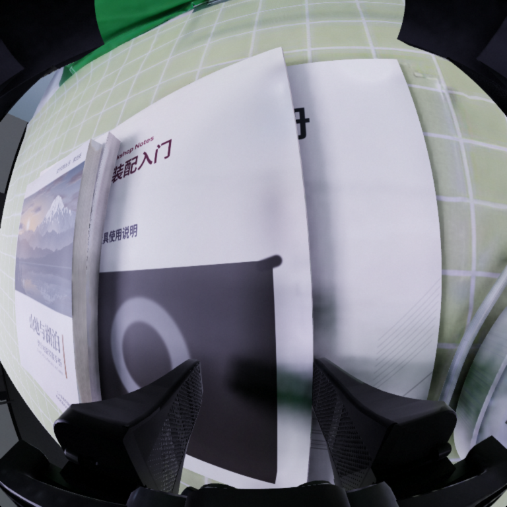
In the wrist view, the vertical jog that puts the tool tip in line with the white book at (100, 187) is 10.6cm up.
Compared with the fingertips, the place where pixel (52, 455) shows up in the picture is lower.
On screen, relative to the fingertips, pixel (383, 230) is higher.
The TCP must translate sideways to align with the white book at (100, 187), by 12.3cm left.
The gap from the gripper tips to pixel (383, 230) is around 9.3cm.
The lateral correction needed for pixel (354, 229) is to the right.
